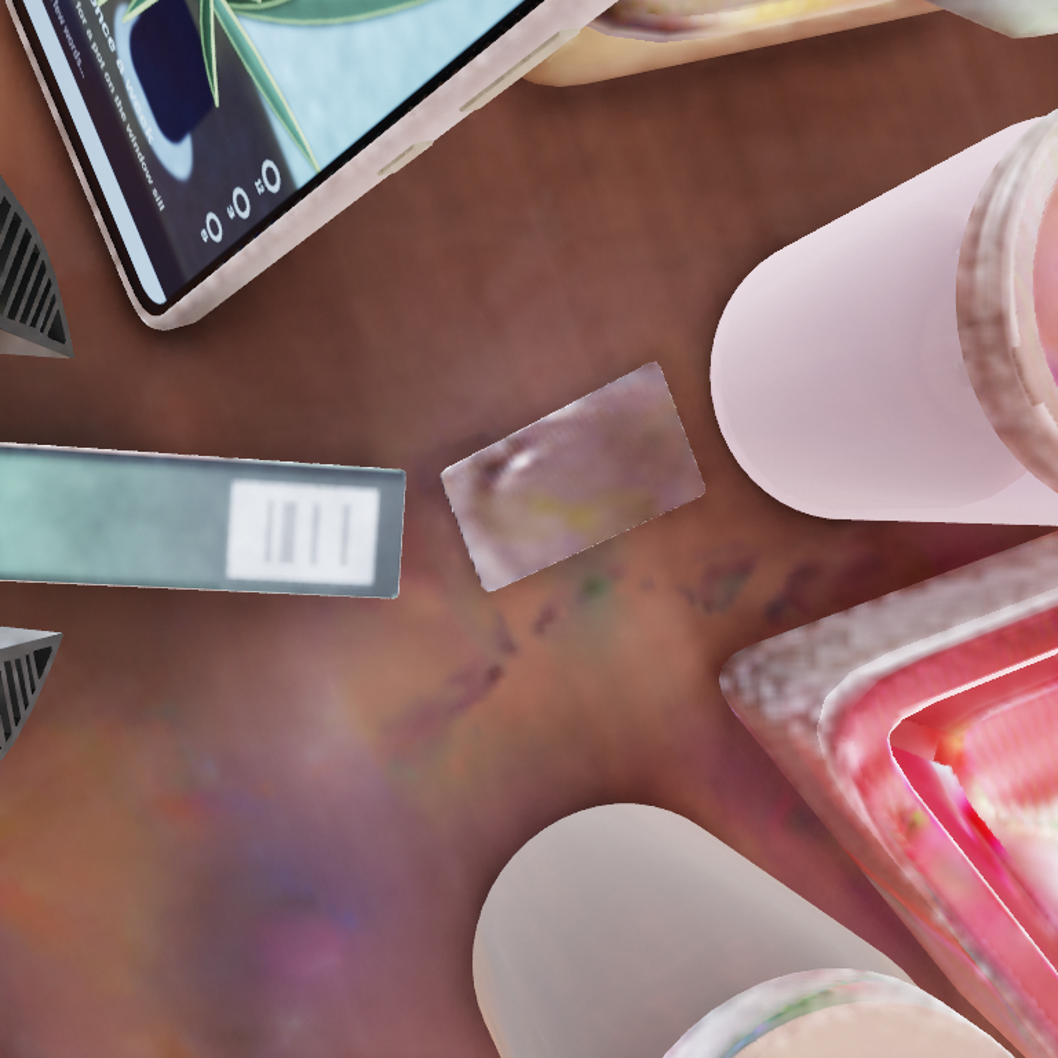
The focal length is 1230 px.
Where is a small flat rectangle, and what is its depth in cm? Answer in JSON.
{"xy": [565, 455], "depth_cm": 26.8}
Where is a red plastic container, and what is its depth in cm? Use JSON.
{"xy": [795, 711], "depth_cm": 20.3}
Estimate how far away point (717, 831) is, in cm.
27.9
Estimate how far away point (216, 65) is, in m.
0.19
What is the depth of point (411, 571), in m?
0.26
